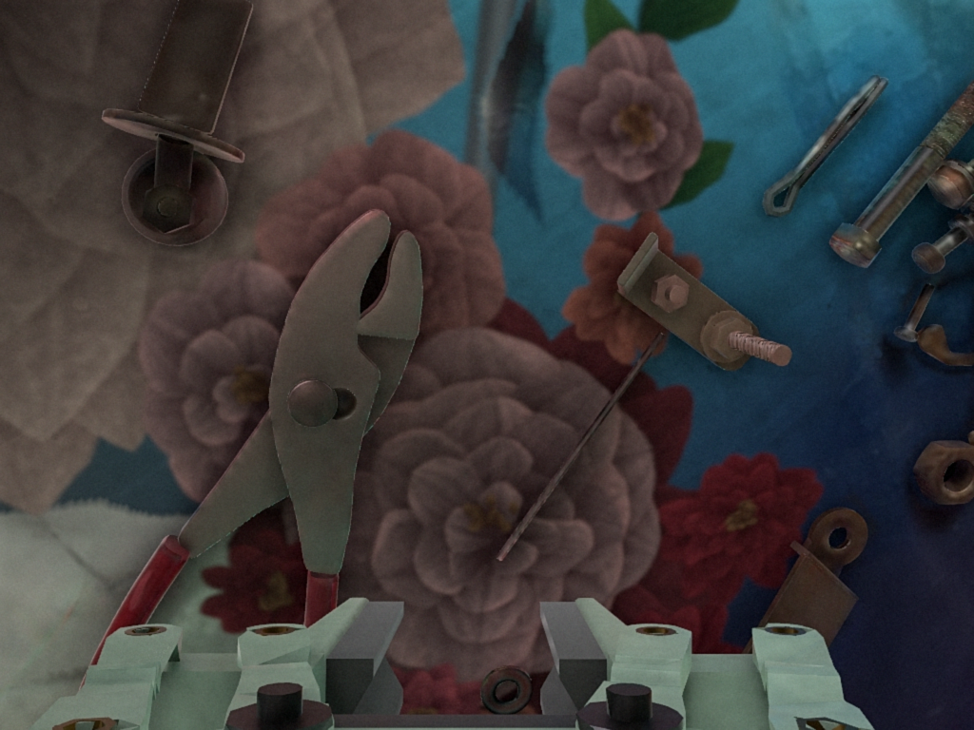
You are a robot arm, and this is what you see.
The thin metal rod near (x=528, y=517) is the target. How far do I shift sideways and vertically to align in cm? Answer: right 1.4cm; up 2.5cm
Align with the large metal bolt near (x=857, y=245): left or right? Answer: right
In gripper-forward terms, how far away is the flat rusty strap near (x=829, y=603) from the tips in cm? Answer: 6.3cm
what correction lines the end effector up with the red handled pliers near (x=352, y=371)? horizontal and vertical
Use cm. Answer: left 3.0cm; up 6.2cm
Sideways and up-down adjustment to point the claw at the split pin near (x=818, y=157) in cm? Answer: right 9.1cm; up 12.0cm
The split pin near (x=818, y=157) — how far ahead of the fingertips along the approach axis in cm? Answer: 3.2cm
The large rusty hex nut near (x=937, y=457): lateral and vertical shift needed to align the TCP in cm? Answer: right 13.3cm; up 4.1cm
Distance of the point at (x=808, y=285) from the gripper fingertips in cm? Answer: 13.5cm
